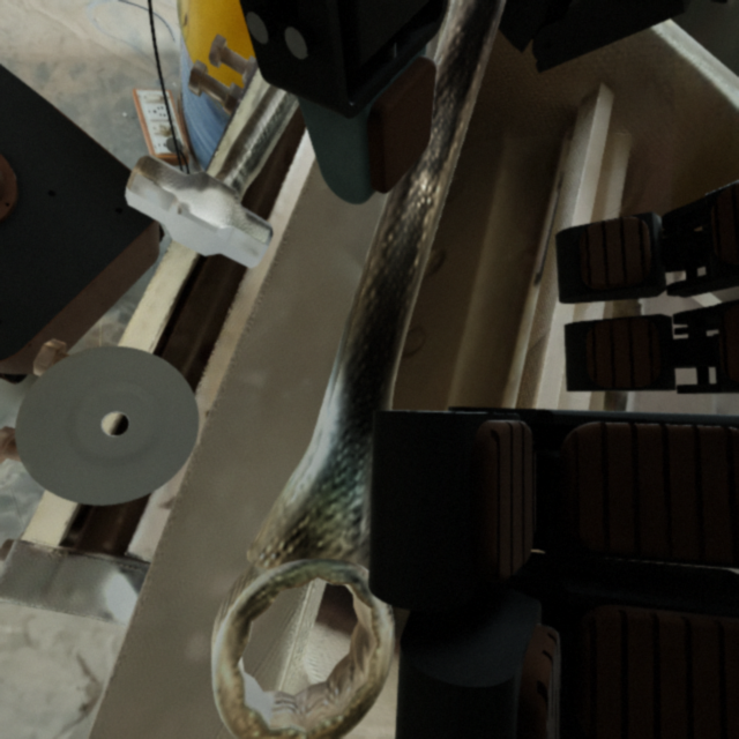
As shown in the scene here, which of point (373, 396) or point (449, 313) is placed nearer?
point (373, 396)

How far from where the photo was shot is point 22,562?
267mm

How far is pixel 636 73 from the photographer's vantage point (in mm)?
391

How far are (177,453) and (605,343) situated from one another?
0.28 m

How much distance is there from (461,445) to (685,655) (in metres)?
0.04

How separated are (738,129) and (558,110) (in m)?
0.17

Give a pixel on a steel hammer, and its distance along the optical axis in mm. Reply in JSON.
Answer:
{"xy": [195, 222], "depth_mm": 284}

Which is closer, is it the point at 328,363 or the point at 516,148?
the point at 328,363

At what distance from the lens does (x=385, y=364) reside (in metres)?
0.09

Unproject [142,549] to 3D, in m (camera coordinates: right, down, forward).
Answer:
(-0.163, 0.129, 0.293)

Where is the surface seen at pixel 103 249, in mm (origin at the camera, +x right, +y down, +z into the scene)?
(-519, -233, 794)

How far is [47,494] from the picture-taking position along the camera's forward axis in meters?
0.26

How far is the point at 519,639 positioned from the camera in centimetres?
4.3

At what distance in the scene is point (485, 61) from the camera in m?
0.12

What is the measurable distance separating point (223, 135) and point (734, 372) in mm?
405

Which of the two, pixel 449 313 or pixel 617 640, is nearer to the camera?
pixel 617 640

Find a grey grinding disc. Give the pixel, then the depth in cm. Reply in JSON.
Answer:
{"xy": [148, 389], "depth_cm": 28.8}

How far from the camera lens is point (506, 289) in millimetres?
431

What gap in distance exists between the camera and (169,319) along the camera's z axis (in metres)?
0.33
